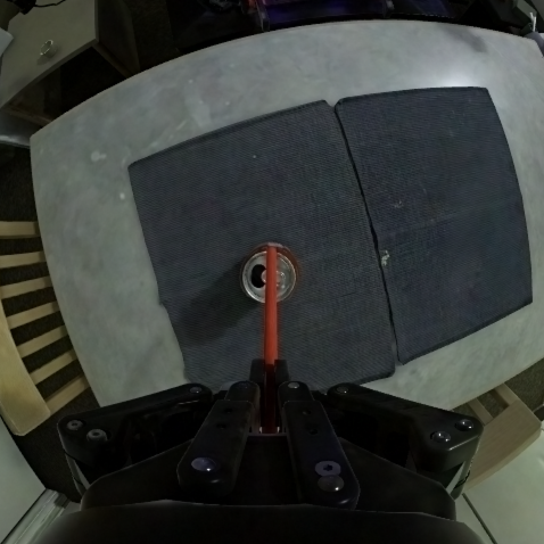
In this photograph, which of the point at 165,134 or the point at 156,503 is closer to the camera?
the point at 156,503

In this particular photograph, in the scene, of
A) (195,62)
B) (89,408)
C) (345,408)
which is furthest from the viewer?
(89,408)

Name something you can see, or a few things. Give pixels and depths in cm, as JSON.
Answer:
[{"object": "dark blue cloth", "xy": [408, 141], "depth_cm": 38.5}, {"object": "chair", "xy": [6, 368], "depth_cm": 36.7}]

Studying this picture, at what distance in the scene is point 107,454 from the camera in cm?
5.6

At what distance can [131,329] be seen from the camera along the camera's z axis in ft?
1.431

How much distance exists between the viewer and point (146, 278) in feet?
1.390

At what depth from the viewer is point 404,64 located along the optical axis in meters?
0.367

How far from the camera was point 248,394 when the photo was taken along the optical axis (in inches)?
3.83

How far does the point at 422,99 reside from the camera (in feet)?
1.223

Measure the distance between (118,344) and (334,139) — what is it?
0.483 meters

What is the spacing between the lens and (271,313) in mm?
185

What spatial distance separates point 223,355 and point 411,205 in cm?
37.3

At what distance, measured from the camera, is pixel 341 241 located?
40.8cm

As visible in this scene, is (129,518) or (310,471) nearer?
(129,518)

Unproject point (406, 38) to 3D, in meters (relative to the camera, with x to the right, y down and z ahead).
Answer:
(0.243, -0.420, 0.358)

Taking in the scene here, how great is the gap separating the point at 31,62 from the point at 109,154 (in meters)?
0.958

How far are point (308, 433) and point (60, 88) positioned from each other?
73.87 inches

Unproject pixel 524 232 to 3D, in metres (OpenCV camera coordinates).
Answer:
(0.480, -0.073, 0.397)
